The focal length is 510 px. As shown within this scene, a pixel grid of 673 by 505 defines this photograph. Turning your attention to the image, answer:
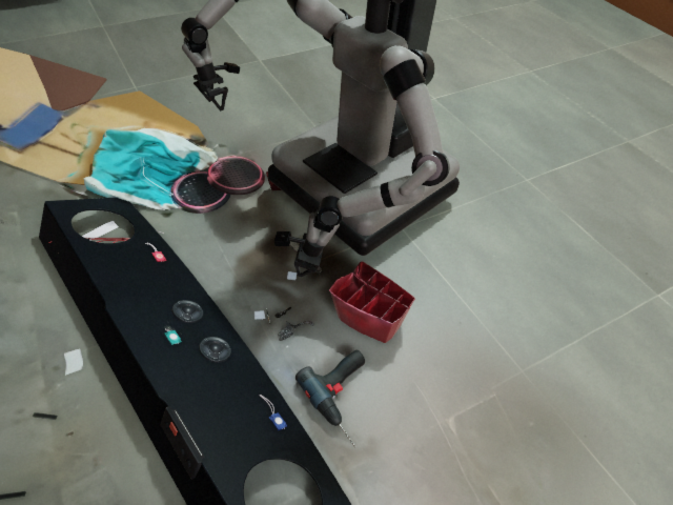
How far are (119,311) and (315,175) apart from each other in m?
0.702

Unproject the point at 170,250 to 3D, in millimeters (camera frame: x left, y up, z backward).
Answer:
(526, 5, -1626)

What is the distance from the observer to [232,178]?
183.5 centimetres

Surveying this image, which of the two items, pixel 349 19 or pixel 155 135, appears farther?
pixel 155 135

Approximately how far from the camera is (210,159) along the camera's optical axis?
190.5 centimetres

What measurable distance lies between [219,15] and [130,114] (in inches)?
30.00

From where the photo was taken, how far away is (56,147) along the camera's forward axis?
6.346ft

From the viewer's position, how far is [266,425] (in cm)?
123.8

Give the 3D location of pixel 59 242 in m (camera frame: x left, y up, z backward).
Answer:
(0.829, 0.030, -1.532)

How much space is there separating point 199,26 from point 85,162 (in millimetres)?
720

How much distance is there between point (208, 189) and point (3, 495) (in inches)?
41.47

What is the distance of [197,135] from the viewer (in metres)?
2.033

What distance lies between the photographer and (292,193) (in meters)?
1.715

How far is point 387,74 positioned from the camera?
1222 mm

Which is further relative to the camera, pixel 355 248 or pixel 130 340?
pixel 355 248

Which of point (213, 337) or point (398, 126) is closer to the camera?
point (213, 337)

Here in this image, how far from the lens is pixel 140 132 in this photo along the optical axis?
1922mm

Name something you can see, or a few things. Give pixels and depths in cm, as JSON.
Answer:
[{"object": "red plastic bin", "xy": [384, 309], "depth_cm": 146.8}, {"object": "teal cloth", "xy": [127, 184], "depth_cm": 174.2}, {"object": "long black board", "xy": [206, 426], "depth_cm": 117.2}, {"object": "pink-rimmed grey disc", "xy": [218, 176], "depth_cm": 183.3}]
